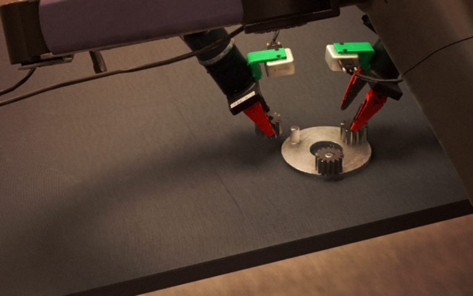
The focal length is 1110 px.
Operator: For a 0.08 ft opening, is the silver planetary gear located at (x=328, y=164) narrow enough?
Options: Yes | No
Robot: No
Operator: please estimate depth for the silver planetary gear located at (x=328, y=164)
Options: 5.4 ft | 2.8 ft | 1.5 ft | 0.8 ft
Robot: 5.4 ft
